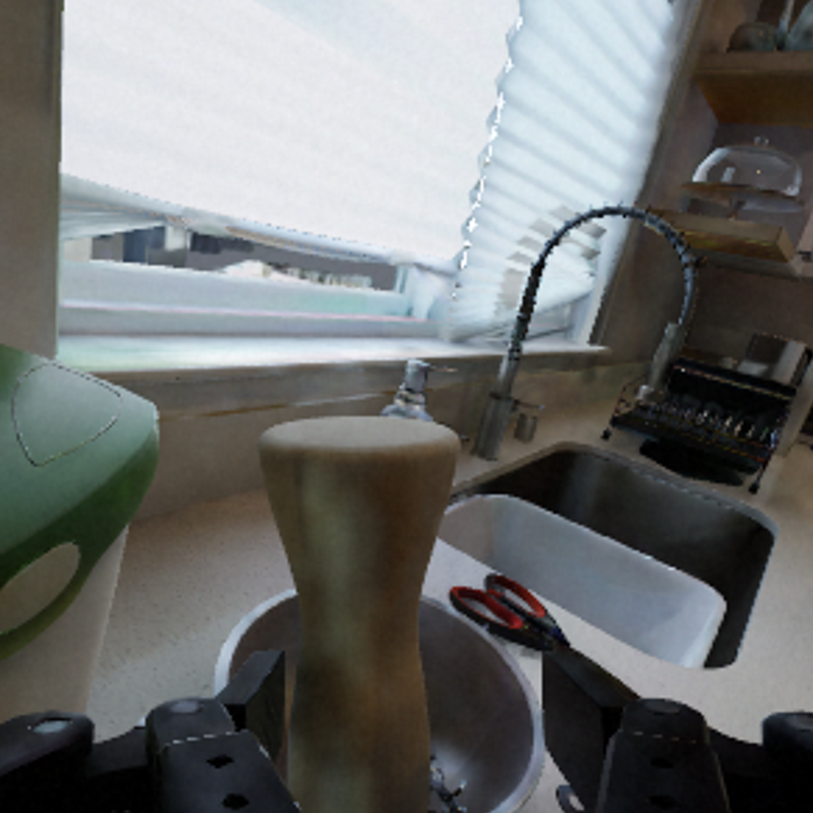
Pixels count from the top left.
Side offset from my fingertips to the surface at x=445, y=632, in millimeters? 38mm right.
Determine whether the surface at x=76, y=523 is within 230mm of the end-effector fingertips. Answer yes or no. Yes.
Tell me whether the jaws would still fall short of the surface at x=445, y=632 once pushed 500mm along their axis. Answer yes or no. No.
